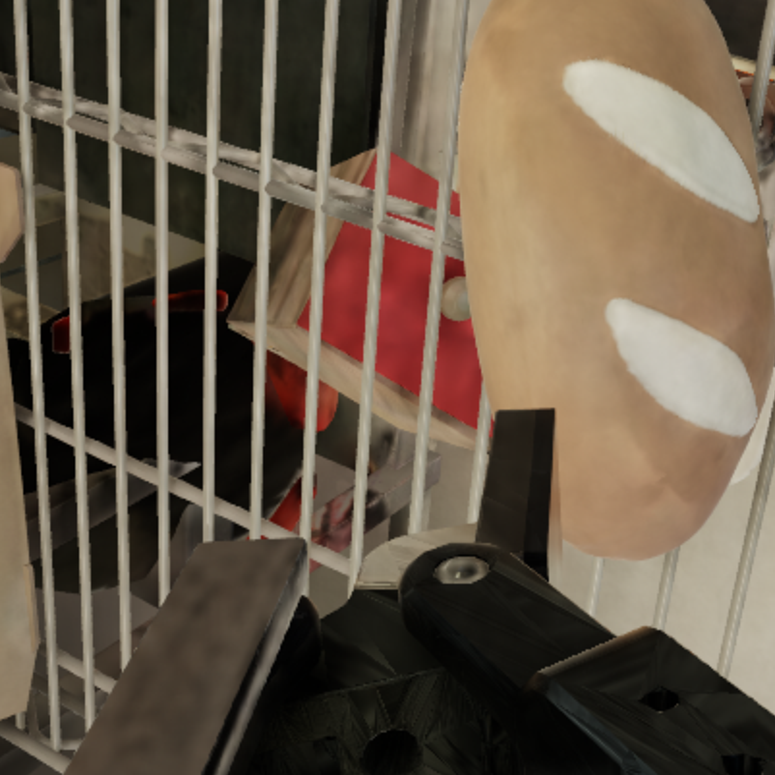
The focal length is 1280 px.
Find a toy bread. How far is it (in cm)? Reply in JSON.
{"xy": [669, 366], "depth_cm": 26.0}
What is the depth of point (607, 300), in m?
0.253
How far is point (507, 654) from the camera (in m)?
0.103
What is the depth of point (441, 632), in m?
0.107
